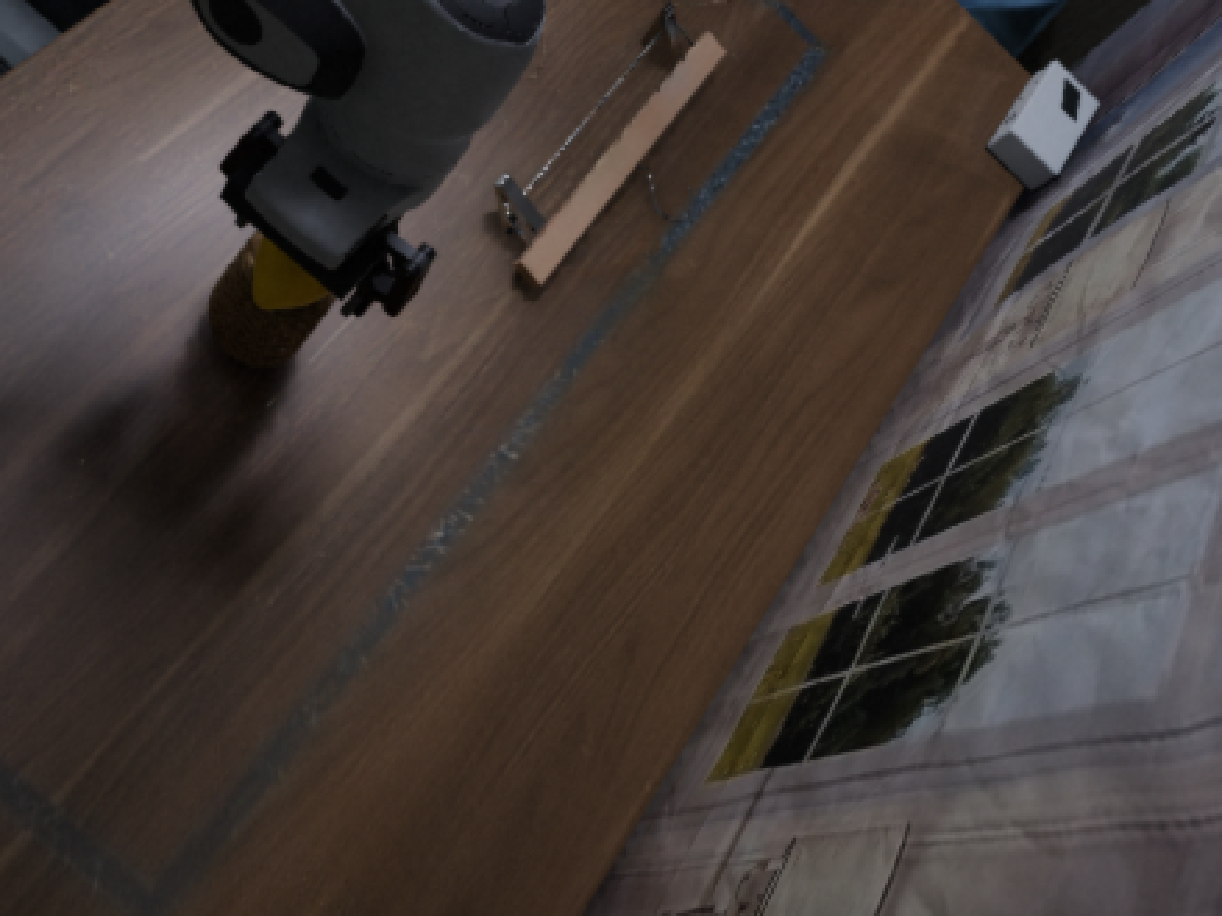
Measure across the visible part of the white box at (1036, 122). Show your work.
True size ≈ 8.5 cm
Edge pixels: (1010, 105), (1076, 149)
Apparent size = sqrt((1076 - 1010)^2 + (149 - 105)^2) = 79 px
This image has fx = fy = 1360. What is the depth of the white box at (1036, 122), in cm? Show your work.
Depth = focal length * true size / apparent size = 1360 * 8.5 / 79 = 146.3 cm
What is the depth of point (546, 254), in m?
1.144
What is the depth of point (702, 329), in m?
1.217
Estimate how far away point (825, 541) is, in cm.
117.8
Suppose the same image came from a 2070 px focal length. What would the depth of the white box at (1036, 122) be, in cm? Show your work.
Depth = focal length * true size / apparent size = 2070 * 8.5 / 79 = 222.7 cm
